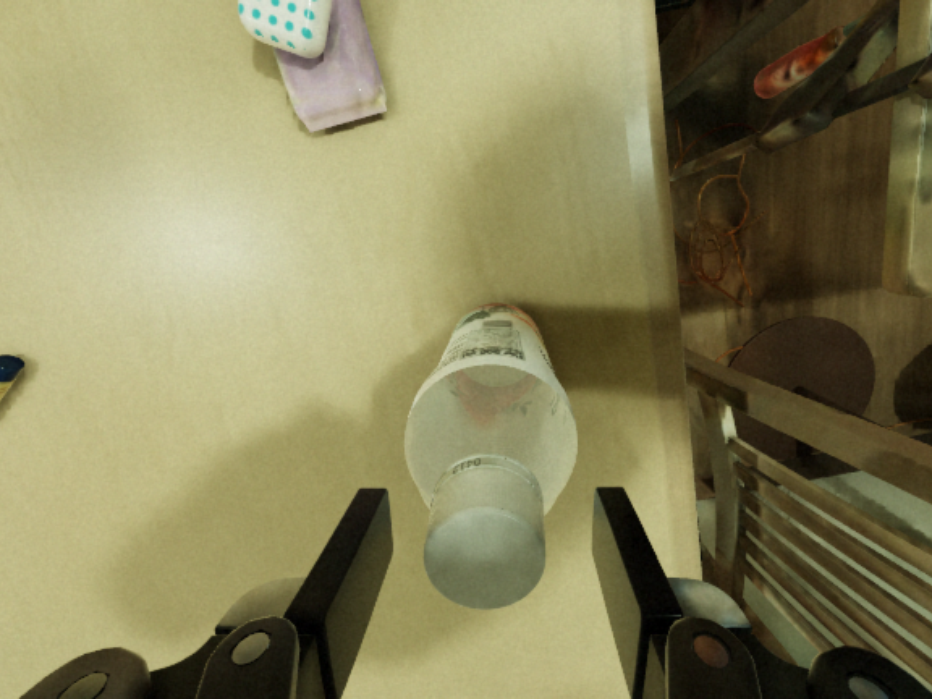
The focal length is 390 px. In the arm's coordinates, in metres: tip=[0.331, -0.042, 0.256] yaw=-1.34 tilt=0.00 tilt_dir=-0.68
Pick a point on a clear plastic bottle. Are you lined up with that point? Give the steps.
Clear plastic bottle: at (487, 392)
Going straight down, the gripper lands at: (498, 344)
Error right in the picture: about -0.001 m
Error up in the picture: about 0.025 m, ignoring height (the point only appears below the landing spot because of the viewpoint)
Picture right, in the arm's axes = (cos(yaw), sin(yaw)) = (cos(-1.34), sin(-1.34)) = (0.229, -0.973)
Picture up, in the arm's axes = (-sin(yaw), cos(yaw)) = (0.973, 0.229)
Move = error right * picture right + error up * picture up = -0.001 * (0.229, -0.973) + 0.025 * (0.973, 0.229) = (0.024, 0.007) m
Goal = tip + move = (0.331, -0.042) + (0.024, 0.007) = (0.355, -0.035) m
Length of the move = sqrt(0.024^2 + 0.007^2) = 0.025 m
Lined up (within 0.02 m)? 0.025 >= 0.02, so no
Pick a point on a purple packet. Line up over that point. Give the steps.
Purple packet: at (356, 84)
Going straight down, the gripper lands at: (498, 344)
Error right in the picture: about -0.084 m
Error up in the picture: about 0.164 m
Picture right, in the arm's axes = (cos(yaw), sin(yaw)) = (cos(-1.34), sin(-1.34)) = (0.229, -0.973)
Picture up, in the arm's axes = (-sin(yaw), cos(yaw)) = (0.973, 0.229)
Move = error right * picture right + error up * picture up = -0.084 * (0.229, -0.973) + 0.164 * (0.973, 0.229) = (0.140, 0.119) m
Goal = tip + move = (0.331, -0.042) + (0.140, 0.119) = (0.471, 0.077) m
Length of the move = sqrt(0.140^2 + 0.119^2) = 0.184 m
Lined up to begin with (within 0.02 m)? 0.184 >= 0.02, so no
